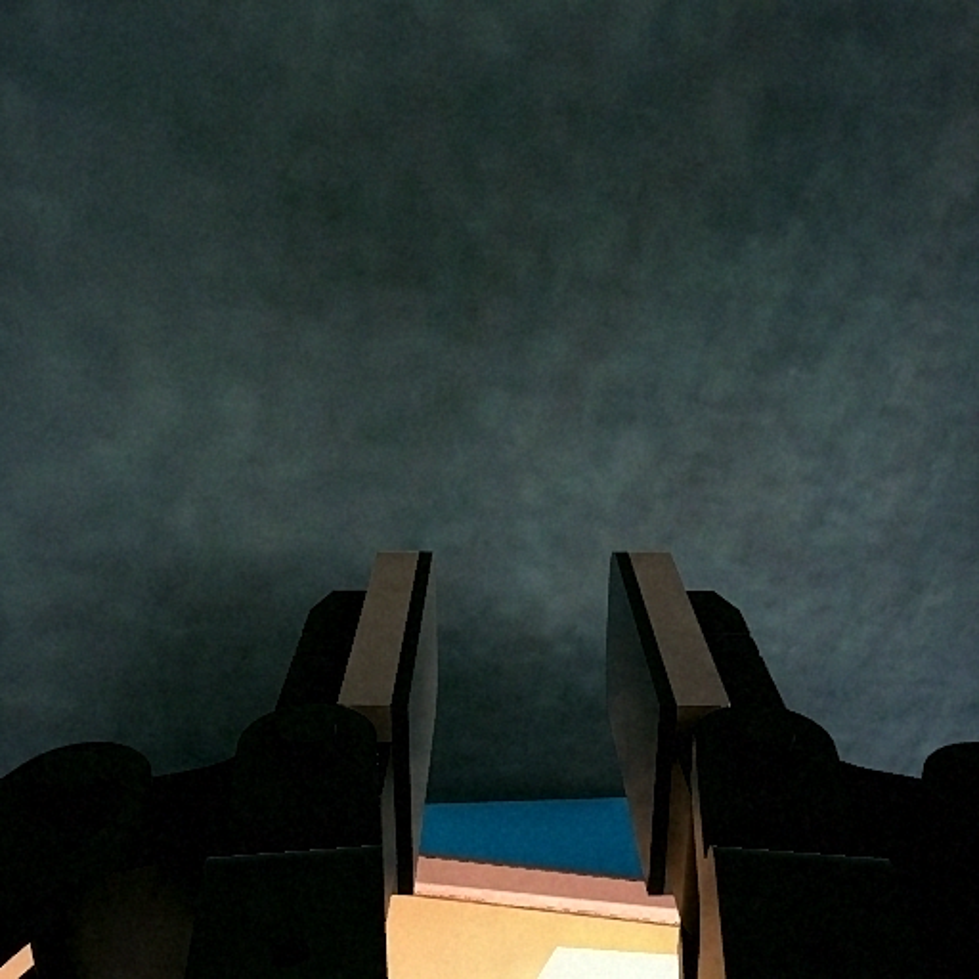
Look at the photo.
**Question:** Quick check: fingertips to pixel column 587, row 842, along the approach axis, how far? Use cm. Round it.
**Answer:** I'd say 9 cm.

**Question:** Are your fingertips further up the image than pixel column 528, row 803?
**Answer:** Yes.

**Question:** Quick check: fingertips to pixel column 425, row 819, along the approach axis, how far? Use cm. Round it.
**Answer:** I'd say 9 cm.

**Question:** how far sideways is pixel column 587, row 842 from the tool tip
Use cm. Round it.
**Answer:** Estimate: 2 cm right.

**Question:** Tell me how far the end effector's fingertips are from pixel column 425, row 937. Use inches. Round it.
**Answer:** Looks like 3 in.

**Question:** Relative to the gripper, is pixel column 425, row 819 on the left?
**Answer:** yes

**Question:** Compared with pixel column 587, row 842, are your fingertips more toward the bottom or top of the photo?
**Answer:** The fingertips are closer to the top edge than pixel column 587, row 842.

